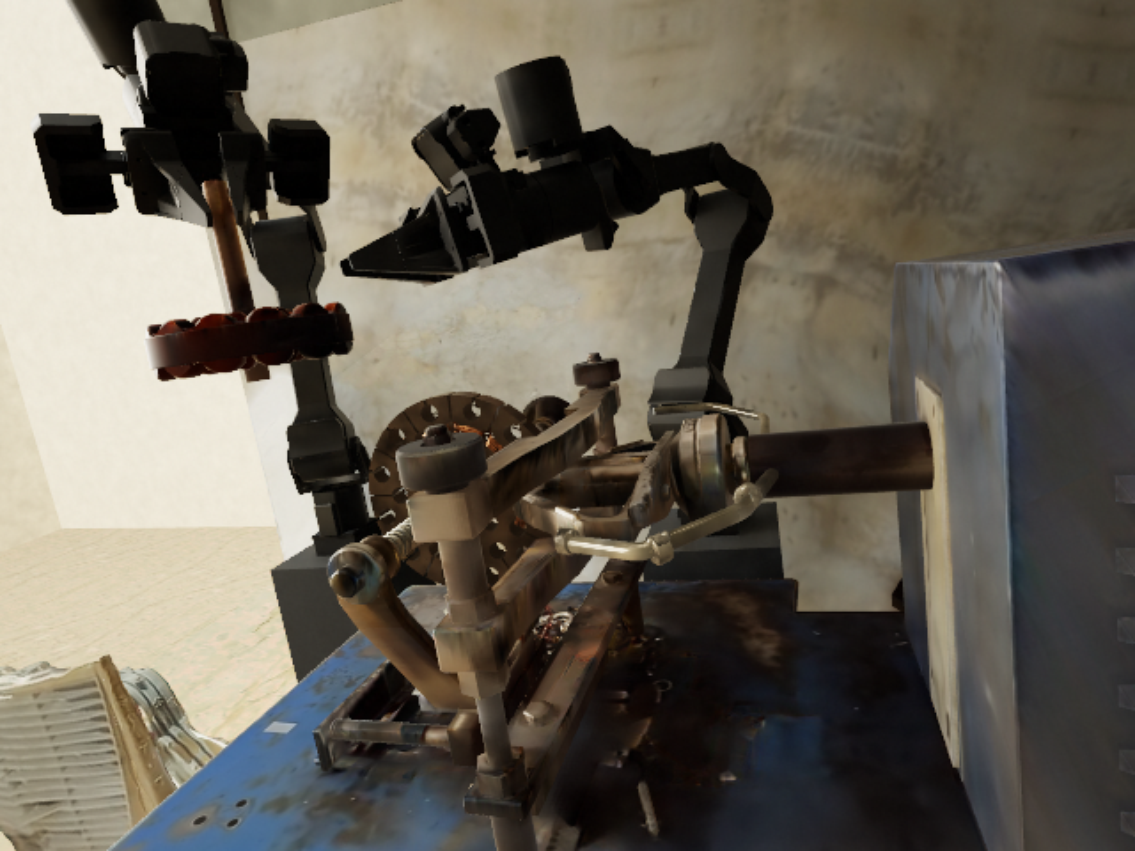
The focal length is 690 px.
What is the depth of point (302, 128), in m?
0.518
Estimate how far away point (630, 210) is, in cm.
58.8
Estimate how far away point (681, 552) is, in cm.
70.0
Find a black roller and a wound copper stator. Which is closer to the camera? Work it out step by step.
Black roller: pixel (467, 461), depth ≈ 26.3 cm
Wound copper stator: pixel (222, 351), depth ≈ 41.6 cm
Compare the depths: 26.3 < 41.6
Answer: black roller
